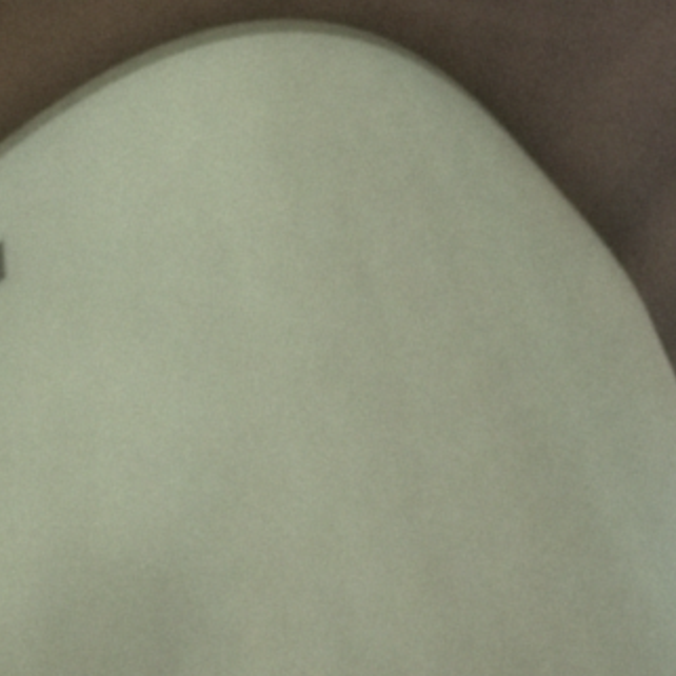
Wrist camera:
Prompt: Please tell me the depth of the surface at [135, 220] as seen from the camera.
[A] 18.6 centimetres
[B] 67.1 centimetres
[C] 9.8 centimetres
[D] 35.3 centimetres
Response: [A] 18.6 centimetres

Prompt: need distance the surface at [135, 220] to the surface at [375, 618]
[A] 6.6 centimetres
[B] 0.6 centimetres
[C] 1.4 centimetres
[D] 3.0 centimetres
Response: [A] 6.6 centimetres

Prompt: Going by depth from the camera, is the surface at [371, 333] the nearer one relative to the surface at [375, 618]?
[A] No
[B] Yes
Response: [A] No

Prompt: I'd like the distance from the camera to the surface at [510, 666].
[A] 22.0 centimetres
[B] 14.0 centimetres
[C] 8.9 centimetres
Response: [B] 14.0 centimetres

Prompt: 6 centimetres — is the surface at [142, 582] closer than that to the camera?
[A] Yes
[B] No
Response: [B] No

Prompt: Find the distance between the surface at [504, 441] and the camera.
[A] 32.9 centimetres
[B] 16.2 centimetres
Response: [B] 16.2 centimetres

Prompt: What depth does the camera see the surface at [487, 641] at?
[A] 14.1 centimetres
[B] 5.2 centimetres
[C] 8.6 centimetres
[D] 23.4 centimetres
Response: [A] 14.1 centimetres

